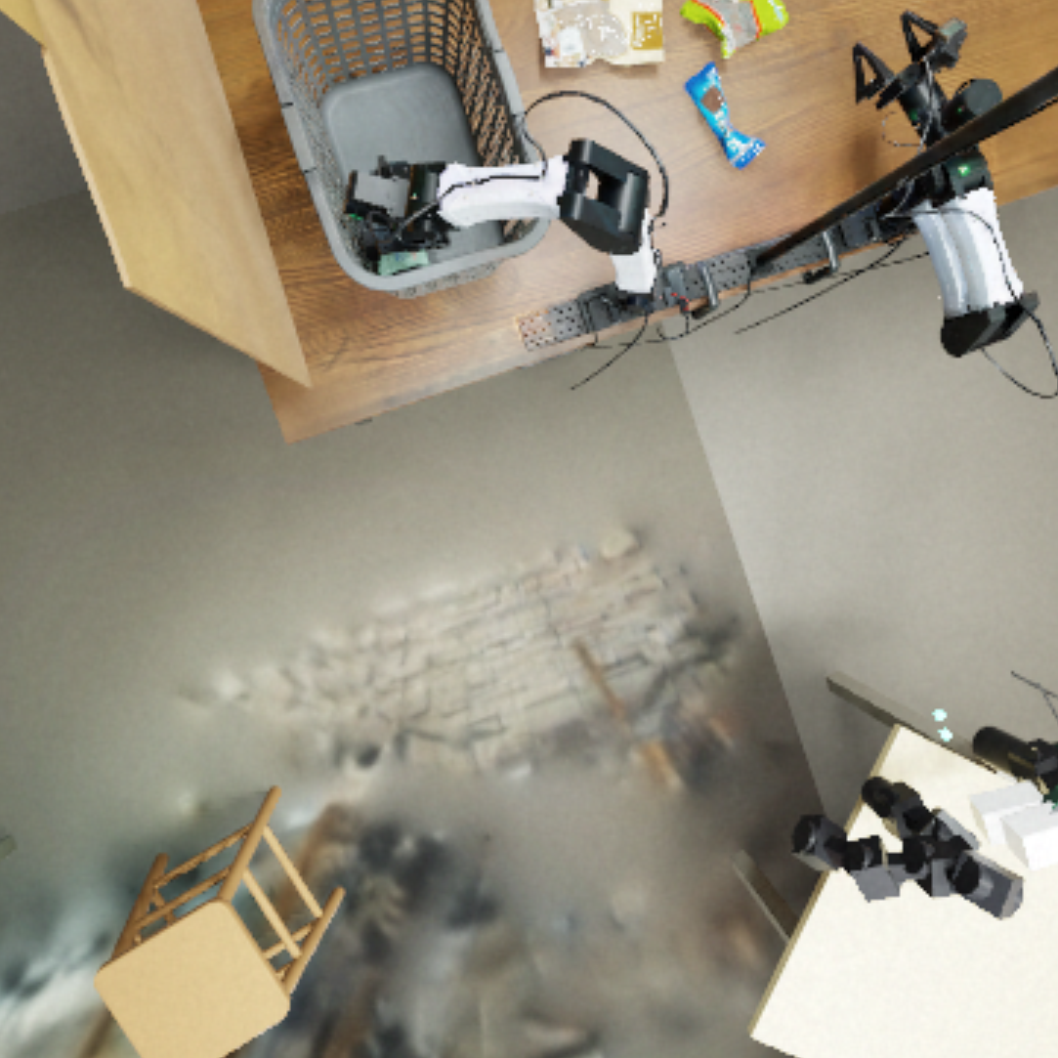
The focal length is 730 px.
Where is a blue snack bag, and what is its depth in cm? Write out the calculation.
Location: (698, 83)
Endpoints: (697, 73), (752, 160)
Size in the image = sqrt((752 - 697)^2 + (160 - 73)^2) = 103 px
Physical size: about 18.0 cm
Depth = focal length * physical size / size in the image = 730 * 18.0 / 103 = 127.6 cm
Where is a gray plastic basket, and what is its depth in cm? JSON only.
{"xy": [361, 121], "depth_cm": 119.2}
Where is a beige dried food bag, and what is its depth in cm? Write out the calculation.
Location: (587, 30)
Endpoints: (539, 24), (661, 24)
Size in the image = 661 - 539 = 122 px
Physical size: about 21.3 cm
Depth = focal length * physical size / size in the image = 730 * 21.3 / 122 = 127.5 cm
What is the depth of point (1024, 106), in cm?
70.0
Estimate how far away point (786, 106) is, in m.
1.318
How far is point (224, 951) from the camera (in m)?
1.504
